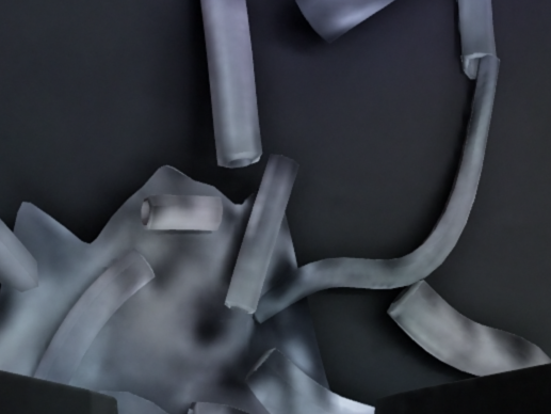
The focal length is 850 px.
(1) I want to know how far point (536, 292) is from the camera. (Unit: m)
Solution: Roughly 0.180 m from the viewpoint.
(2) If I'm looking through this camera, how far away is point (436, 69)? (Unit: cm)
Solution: Looks like 18.1 cm.
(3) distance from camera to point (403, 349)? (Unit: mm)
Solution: Maybe 174 mm.
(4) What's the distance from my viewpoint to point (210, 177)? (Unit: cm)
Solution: Looks like 17.0 cm.
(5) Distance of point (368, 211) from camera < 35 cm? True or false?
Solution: True.
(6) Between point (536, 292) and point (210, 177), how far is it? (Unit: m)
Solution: Roughly 0.072 m in a straight line.
